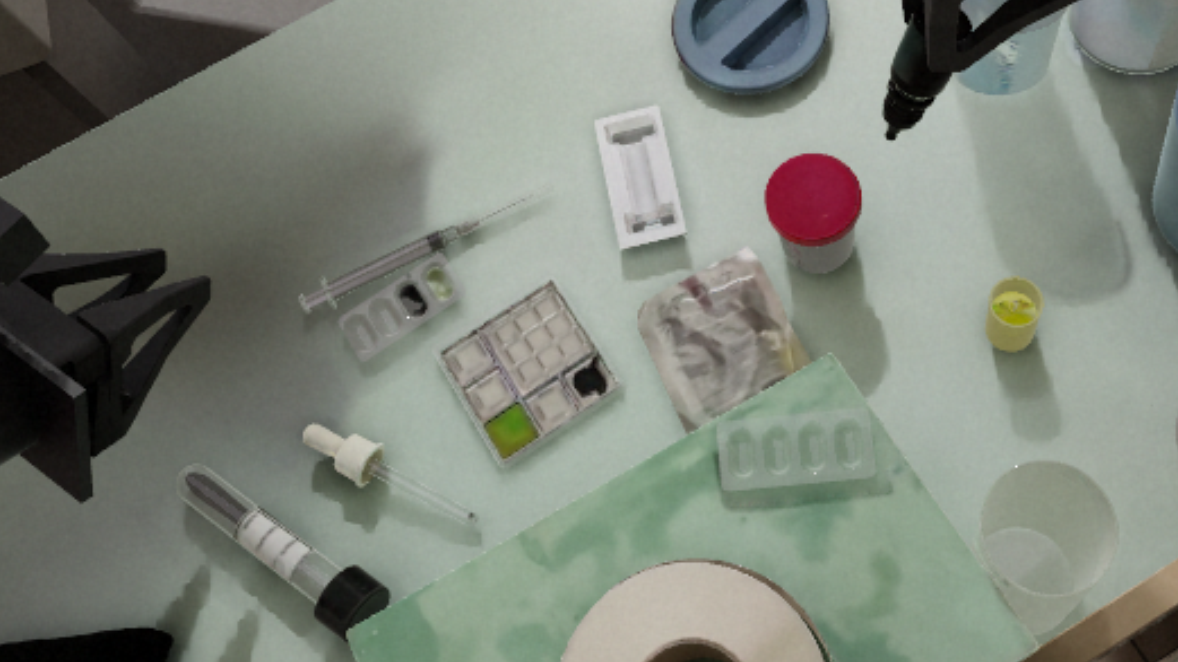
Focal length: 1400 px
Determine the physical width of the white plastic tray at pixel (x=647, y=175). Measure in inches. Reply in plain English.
Somewhere near 1.5 inches.

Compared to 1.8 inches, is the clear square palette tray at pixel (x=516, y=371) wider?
yes

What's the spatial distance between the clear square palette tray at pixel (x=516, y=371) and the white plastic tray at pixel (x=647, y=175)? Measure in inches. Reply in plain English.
Roughly 5.1 inches.

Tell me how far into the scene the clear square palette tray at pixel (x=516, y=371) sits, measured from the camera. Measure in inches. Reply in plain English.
About 29.0 inches from the camera.

